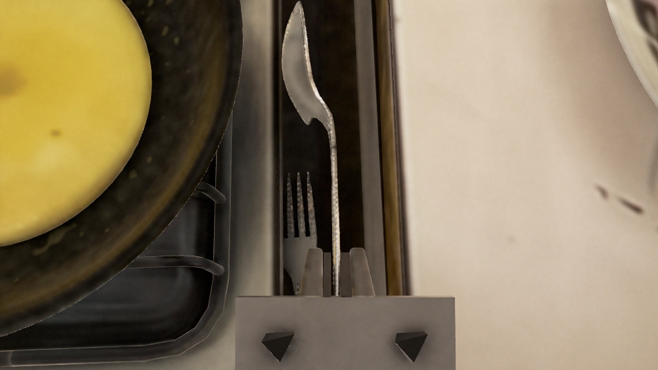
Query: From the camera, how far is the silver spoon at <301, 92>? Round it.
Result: Maybe 29 cm.
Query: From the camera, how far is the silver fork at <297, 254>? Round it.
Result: Maybe 45 cm.
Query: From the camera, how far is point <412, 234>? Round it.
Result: Maybe 23 cm.
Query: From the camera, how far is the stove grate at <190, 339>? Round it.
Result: Maybe 31 cm.
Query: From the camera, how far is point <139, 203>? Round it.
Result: Maybe 29 cm.
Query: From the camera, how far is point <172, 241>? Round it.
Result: Maybe 34 cm.
